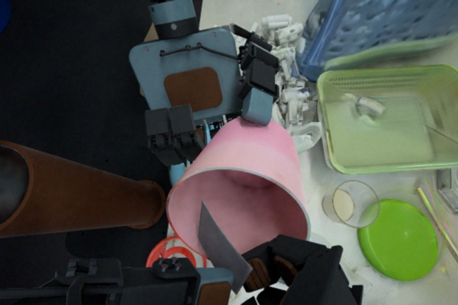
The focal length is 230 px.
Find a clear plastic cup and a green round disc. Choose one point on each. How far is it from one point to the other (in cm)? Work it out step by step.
Clear plastic cup: pixel (365, 205), depth: about 42.7 cm
Green round disc: pixel (391, 247), depth: about 42.9 cm
Offset across the image: about 9.6 cm
Depth offset = 42.9 - 42.7 = 0.2 cm
Total distance = sqrt(offset across the image^2 + depth offset^2) = sqrt(9.6^2 + 0.2^2) = 9.6 cm
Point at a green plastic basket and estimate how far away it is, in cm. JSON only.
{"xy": [438, 105], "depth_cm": 48.2}
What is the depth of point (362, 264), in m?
0.438
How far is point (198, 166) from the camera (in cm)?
13.9
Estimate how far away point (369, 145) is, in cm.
49.8
